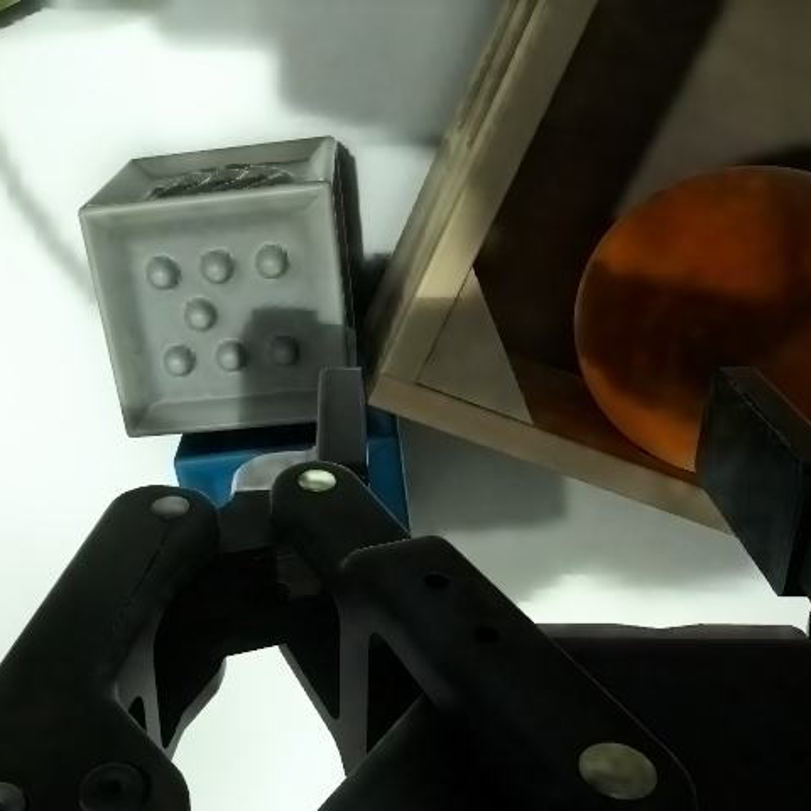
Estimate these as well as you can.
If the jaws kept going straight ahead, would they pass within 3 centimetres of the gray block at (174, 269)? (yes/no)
No.
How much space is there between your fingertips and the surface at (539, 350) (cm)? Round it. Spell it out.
Nine centimetres.
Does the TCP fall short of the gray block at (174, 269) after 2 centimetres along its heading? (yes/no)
Yes.
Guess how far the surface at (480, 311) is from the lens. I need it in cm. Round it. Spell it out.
Twenty-one centimetres.
